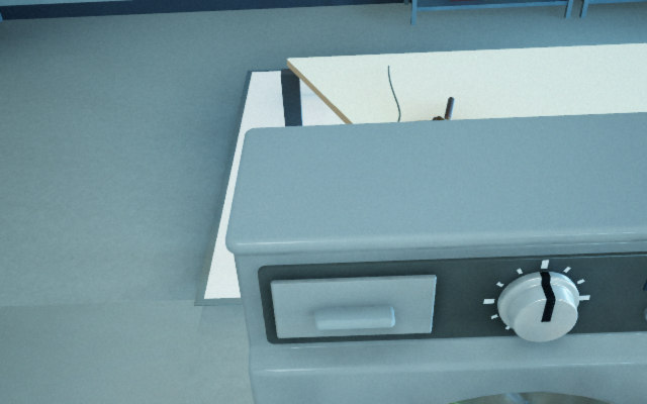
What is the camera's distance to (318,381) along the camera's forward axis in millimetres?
414

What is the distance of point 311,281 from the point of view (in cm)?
37.5

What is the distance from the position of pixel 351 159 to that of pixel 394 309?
0.111m

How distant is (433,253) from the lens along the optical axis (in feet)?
1.215

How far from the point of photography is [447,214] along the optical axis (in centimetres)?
37.6

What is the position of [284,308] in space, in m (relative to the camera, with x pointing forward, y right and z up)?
(0.387, -0.025, -0.068)

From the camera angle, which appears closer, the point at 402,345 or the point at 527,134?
the point at 402,345

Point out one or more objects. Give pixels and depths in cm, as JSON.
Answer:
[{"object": "washing machine dial", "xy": [525, 297], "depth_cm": 37.2}, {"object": "washing machine soap drawer", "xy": [328, 300], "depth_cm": 38.3}]

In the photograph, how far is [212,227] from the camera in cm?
234.7

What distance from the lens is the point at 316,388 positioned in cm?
41.8

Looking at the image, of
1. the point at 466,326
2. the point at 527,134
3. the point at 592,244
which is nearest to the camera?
the point at 592,244

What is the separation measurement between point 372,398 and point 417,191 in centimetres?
14.9

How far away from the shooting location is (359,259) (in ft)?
1.223

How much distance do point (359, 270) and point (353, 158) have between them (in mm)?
94

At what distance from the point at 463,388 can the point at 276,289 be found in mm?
152

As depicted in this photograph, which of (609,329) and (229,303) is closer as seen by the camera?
(609,329)

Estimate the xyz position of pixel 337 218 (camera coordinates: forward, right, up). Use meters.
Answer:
(0.377, 0.008, -0.010)

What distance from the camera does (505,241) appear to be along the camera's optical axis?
0.363 m
